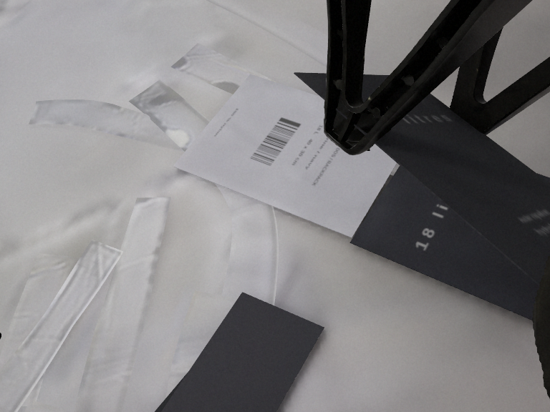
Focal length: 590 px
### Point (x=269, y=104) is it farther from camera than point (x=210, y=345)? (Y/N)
Y

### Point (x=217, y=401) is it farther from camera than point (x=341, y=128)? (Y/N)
Y

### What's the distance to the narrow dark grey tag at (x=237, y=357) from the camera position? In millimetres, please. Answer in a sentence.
The image puts the narrow dark grey tag at (x=237, y=357) at a depth of 232 mm.

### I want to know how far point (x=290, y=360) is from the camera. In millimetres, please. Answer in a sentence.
From the lens, point (x=290, y=360) is about 230 mm away.

